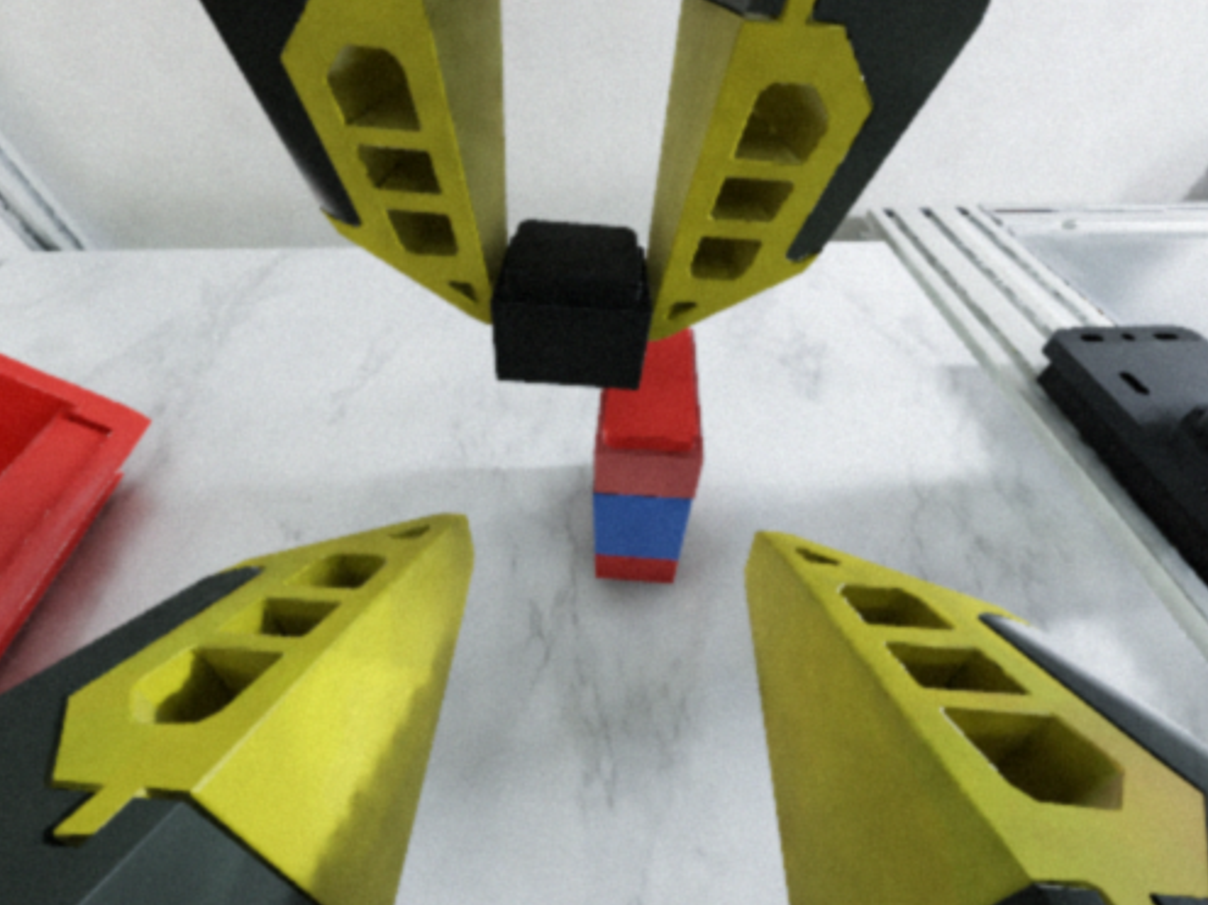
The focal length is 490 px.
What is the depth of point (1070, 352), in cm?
24.6
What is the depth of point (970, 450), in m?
0.24
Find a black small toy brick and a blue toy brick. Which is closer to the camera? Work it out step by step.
Black small toy brick: pixel (557, 332), depth ~ 9.7 cm
Blue toy brick: pixel (628, 528), depth ~ 16.8 cm
Depths: 9.7 < 16.8
Closer: black small toy brick
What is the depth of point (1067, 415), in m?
0.25
